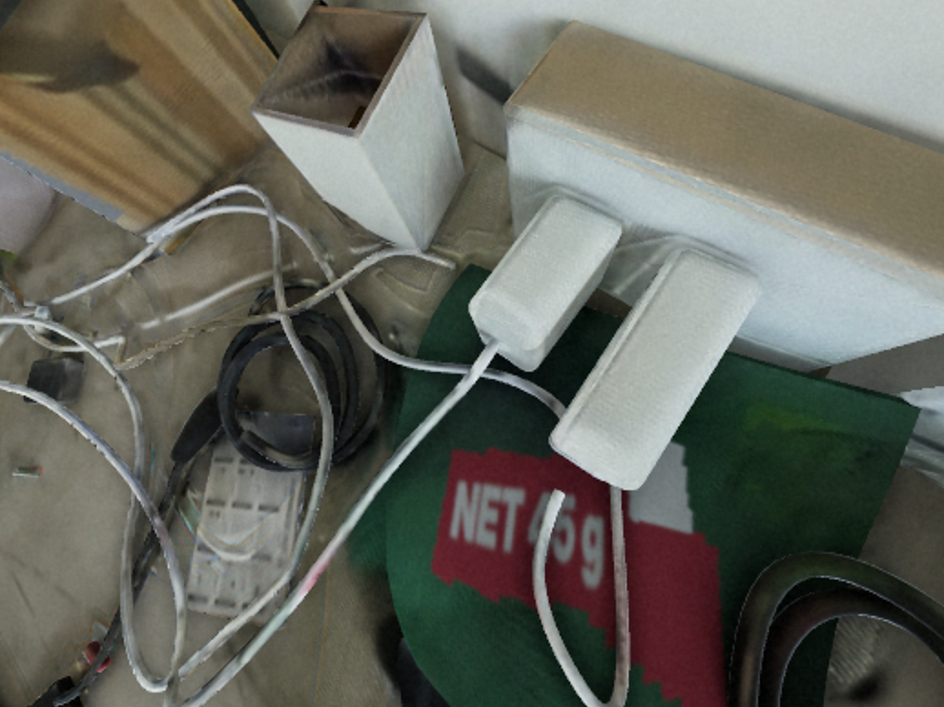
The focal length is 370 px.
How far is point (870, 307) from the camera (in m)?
0.09
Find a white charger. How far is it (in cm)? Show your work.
Position in the image: (638, 421)
Edge pixels: (588, 471), (723, 262)
Span in the image = sqrt((723 - 588)^2 + (471 - 262)^2) = 249 px
Actual span ≈ 6.6 cm
Depth = focal length * actual span / span in the image = 370 * 6.6 / 249 = 9.8 cm
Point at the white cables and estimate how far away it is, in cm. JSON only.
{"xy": [287, 609], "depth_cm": 11.4}
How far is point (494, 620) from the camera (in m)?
0.12
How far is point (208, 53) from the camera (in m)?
0.19
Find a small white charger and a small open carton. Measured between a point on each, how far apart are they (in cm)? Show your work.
Small white charger: pixel (542, 268), depth ≈ 11.3 cm
Small open carton: pixel (356, 146), depth ≈ 12.4 cm
Gap in the image plane ≈ 7.3 cm
Depth gap = 12.4 - 11.3 = 1.1 cm
Total distance = sqrt(gap in the image plane^2 + depth gap^2) = sqrt(7.3^2 + 1.1^2) = 7.4 cm
